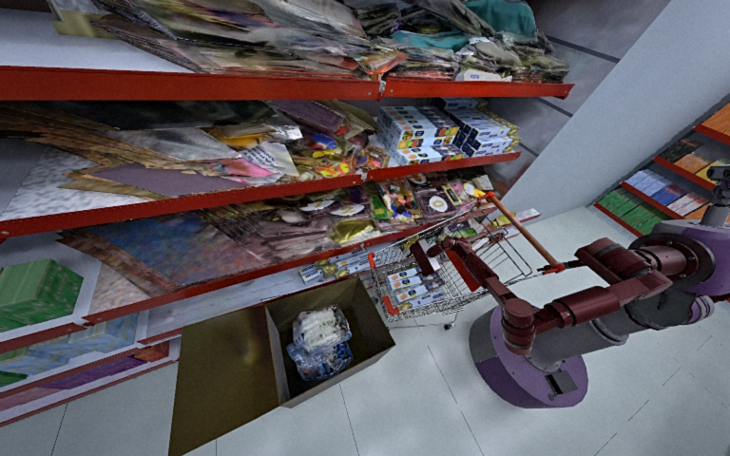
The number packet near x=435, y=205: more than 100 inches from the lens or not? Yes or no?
no
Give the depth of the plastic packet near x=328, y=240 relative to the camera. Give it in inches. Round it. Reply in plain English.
Depth: 39 inches.
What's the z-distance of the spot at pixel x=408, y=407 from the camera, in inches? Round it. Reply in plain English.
I'd estimate 50 inches.
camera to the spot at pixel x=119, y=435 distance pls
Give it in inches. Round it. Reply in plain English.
Its depth is about 40 inches.
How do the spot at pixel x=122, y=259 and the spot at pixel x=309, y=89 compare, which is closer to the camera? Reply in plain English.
It's the spot at pixel x=309, y=89.
